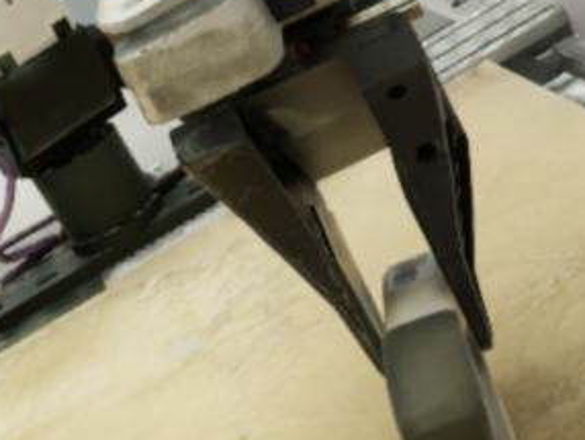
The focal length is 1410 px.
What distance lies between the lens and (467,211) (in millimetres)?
498

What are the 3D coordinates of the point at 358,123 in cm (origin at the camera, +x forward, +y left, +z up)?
(47.9, -2.2, 3.2)

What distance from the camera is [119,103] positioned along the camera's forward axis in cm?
86.5

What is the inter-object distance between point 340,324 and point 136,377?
0.124 metres

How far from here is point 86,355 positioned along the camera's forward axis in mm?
772

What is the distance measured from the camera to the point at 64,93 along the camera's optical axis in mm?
815

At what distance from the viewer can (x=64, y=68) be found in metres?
0.809

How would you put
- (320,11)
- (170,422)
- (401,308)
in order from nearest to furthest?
(320,11)
(401,308)
(170,422)

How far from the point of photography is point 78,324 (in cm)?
82.2

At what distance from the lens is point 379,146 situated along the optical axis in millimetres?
507

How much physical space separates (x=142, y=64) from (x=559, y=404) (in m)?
0.215

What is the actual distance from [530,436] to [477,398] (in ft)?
0.356

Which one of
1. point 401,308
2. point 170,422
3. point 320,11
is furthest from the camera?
point 170,422

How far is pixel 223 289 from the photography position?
29.71 inches

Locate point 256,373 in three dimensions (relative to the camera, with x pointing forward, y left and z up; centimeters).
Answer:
(64.5, 1.6, -7.0)

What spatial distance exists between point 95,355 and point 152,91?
1.358 ft

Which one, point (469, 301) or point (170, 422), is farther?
point (170, 422)

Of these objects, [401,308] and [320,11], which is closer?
[320,11]

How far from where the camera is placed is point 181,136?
426 mm

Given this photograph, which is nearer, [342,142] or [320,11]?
[320,11]

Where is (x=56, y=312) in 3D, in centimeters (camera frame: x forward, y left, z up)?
(84.9, 14.3, -5.6)

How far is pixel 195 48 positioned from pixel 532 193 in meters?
0.329

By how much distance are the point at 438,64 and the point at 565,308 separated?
35.4 cm
